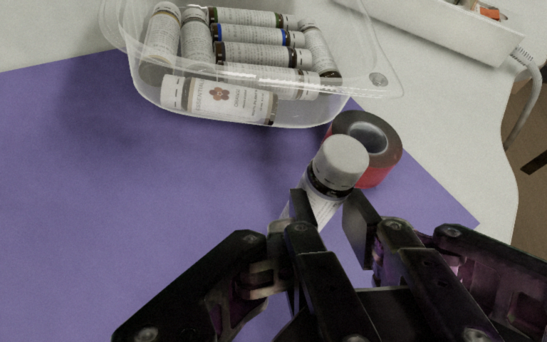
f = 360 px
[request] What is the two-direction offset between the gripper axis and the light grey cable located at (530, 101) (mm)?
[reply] 283 mm right, 13 mm up
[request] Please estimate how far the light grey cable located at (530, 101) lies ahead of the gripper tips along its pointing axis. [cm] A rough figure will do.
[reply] 24 cm
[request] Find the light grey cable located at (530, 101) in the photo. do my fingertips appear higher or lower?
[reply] lower
